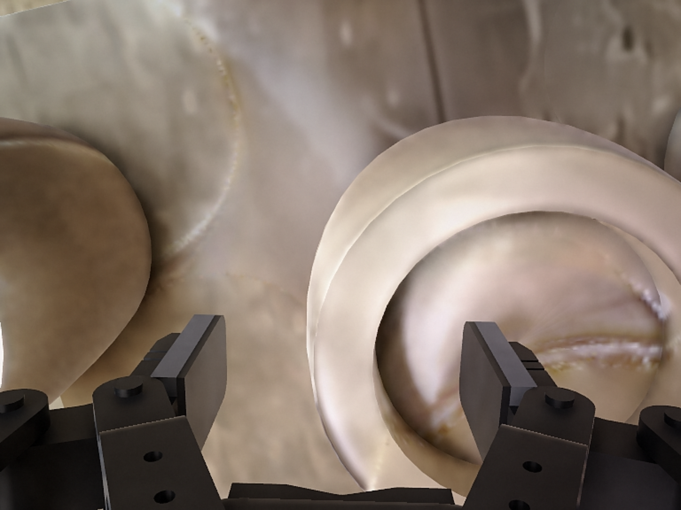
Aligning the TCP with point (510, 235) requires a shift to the right.
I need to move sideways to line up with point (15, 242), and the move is 103 mm left.
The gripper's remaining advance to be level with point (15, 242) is 44 mm.
